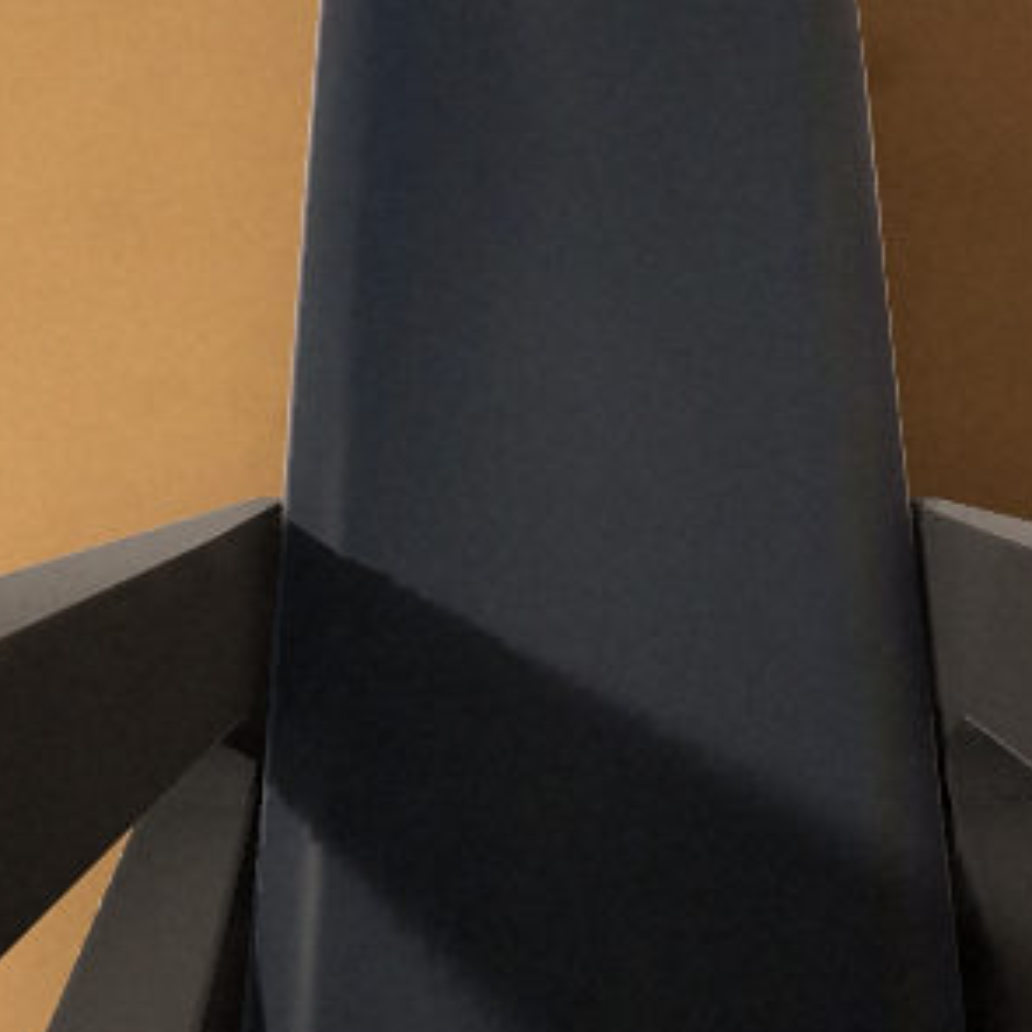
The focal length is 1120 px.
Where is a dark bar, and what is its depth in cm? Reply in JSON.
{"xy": [543, 330], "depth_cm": 6.4}
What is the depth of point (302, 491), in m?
0.06
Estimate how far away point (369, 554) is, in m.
0.06
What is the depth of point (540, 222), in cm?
6.6
